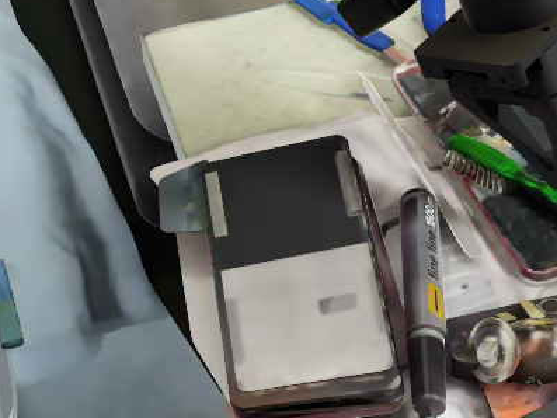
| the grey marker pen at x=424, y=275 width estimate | 1.9 cm |
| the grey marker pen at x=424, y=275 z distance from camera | 99.8 cm |
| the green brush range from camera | 107.0 cm |
